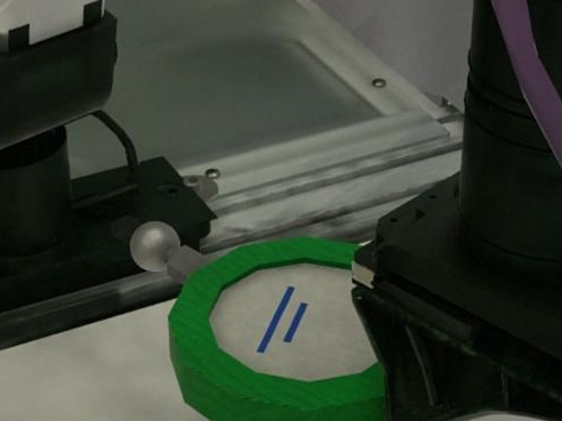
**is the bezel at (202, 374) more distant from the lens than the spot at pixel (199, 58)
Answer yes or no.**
No

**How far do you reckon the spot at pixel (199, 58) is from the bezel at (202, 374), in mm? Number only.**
432

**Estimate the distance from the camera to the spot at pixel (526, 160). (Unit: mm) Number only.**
396

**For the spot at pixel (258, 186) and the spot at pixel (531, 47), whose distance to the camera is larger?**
spot at pixel (258, 186)

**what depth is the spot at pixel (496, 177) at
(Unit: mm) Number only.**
405

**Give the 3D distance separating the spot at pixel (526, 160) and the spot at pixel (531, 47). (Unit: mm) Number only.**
148

